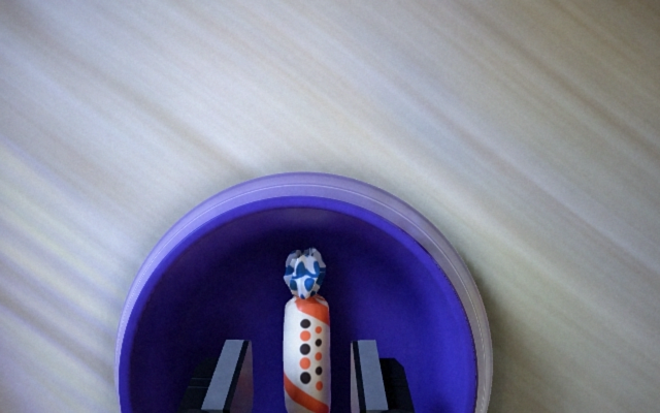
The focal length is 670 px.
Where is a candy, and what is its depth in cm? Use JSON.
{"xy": [308, 388], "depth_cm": 19.7}
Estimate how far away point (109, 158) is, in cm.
22.5
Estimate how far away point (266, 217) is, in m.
0.193
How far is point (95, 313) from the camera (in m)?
0.220
